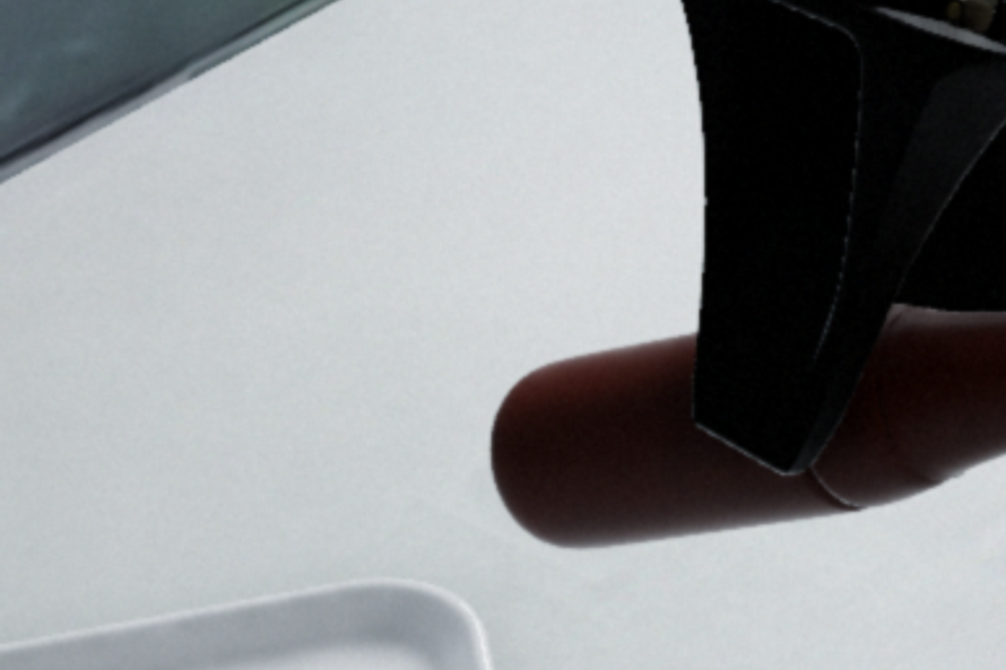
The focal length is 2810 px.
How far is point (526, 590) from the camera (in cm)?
63.4
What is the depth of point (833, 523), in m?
0.651
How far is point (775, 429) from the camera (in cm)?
40.1
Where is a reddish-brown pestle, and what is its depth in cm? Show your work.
Location: (601, 466)
Edge pixels: (901, 303), (930, 487)
Apparent size = sqrt((930 - 901)**2 + (487 - 303)**2) = 186 px
True size ~ 2.7 cm
Depth = focal length * true size / apparent size = 2810 * 2.7 / 186 = 40.8 cm
